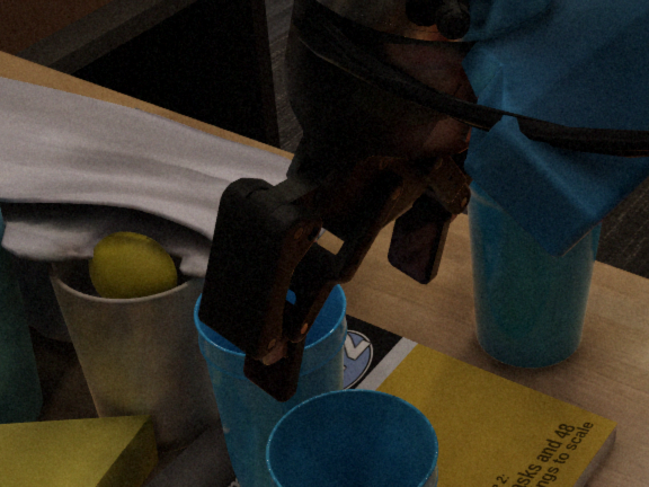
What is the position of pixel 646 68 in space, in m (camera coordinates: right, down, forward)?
(0.095, -0.052, 0.394)

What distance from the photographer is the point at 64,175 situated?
2.482 ft

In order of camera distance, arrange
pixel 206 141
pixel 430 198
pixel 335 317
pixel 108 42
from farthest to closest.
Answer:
pixel 108 42 > pixel 206 141 > pixel 335 317 > pixel 430 198

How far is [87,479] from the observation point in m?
0.689

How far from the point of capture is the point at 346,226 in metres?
0.460

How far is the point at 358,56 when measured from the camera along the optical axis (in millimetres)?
385

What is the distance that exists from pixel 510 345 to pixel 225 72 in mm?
1286

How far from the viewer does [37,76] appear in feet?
3.663

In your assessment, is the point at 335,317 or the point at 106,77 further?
the point at 106,77

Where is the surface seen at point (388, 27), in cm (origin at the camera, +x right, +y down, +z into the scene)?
(1.8, -6.3, 38.9)

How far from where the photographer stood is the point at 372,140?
0.425 meters

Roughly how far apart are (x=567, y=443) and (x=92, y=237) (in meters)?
0.277

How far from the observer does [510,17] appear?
1.291 ft

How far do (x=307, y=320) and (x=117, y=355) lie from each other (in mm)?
255

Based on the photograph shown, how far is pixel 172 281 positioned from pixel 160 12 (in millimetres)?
1119

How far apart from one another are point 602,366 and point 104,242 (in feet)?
0.994

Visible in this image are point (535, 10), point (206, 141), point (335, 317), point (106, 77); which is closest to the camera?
point (535, 10)

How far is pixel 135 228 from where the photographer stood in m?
0.715

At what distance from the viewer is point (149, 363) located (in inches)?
27.67

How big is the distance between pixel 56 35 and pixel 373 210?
1.302m

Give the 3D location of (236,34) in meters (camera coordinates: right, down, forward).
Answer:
(-0.128, -0.303, 1.947)

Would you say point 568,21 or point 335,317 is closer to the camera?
point 568,21

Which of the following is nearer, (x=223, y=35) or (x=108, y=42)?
(x=108, y=42)
